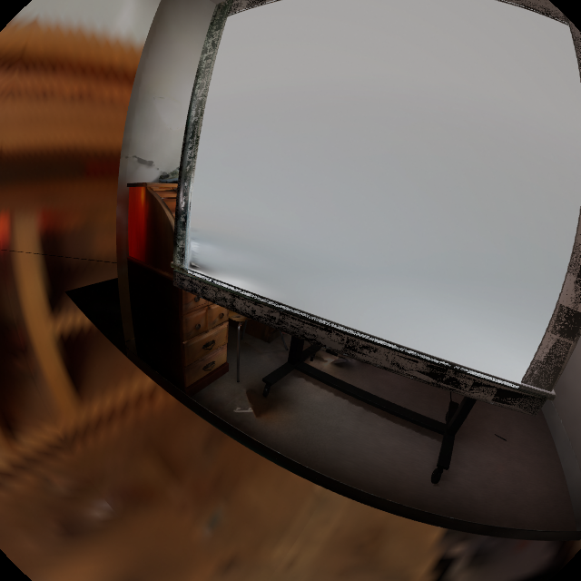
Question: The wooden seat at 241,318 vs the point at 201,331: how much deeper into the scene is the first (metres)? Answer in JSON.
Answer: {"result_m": 0.27}

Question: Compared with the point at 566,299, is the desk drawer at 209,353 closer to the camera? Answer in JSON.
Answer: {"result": false}

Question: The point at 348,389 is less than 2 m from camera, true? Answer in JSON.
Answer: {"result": true}

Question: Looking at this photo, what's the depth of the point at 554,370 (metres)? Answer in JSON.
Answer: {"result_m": 0.46}

